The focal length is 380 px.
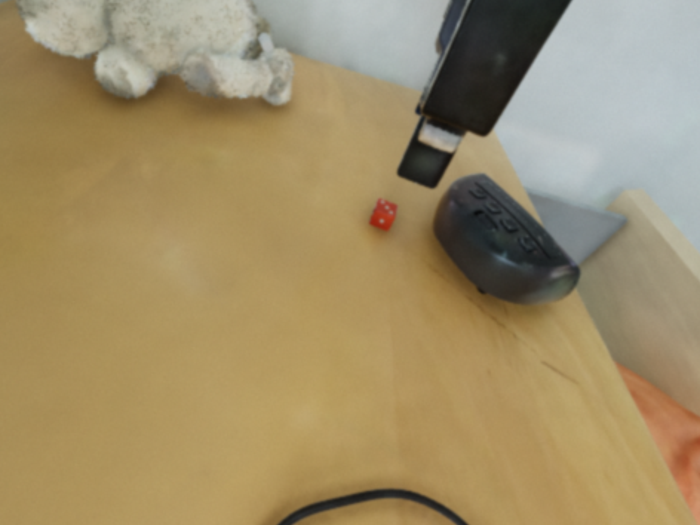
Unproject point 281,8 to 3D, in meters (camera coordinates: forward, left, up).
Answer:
(0.409, 0.084, 0.313)

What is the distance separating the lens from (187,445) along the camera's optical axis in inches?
5.99

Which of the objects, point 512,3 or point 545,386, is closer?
point 512,3

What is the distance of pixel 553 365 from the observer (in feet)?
0.747

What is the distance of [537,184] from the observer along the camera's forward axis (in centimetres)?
60.1

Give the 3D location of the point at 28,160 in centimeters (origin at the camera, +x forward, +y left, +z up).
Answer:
(20.6, 18.4, 6.1)

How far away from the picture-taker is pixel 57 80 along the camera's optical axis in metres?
0.254

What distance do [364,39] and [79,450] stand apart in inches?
18.44

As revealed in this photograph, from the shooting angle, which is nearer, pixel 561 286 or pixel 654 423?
pixel 561 286

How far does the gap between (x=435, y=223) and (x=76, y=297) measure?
20.4cm

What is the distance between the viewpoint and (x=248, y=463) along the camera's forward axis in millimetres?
155

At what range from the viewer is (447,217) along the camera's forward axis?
24.0 centimetres

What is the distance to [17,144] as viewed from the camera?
0.689ft

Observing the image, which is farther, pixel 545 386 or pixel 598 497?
pixel 545 386

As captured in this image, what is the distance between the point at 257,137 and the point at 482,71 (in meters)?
0.204

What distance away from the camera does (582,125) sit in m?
0.516

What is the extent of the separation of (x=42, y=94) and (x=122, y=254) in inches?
6.23
